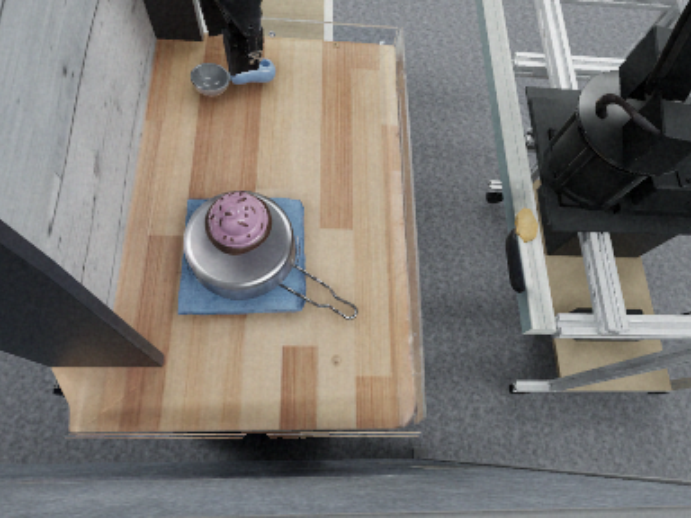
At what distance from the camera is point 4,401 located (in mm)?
929

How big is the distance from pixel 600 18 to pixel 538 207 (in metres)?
0.747

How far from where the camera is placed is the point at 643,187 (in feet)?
1.491

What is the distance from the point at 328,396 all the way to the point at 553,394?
30.91 inches

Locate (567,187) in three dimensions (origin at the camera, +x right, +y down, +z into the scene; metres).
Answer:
(0.212, -0.068, 0.472)

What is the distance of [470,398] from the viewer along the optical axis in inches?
39.74

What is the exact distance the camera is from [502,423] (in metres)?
0.997

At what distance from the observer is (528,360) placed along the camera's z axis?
1.048 m

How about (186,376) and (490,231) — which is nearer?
(186,376)

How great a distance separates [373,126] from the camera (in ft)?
1.647

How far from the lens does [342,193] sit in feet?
1.548

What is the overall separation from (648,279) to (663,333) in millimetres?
784

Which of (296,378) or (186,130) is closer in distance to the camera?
(296,378)

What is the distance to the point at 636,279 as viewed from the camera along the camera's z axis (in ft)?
3.416

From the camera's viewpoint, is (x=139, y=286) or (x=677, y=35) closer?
(x=677, y=35)

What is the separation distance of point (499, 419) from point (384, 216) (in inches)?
27.62

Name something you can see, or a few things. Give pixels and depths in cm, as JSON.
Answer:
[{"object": "blue folded cloth", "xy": [278, 297], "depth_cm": 41.9}]

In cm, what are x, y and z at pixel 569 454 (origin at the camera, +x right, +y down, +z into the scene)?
(44.8, 39.1, 98.8)
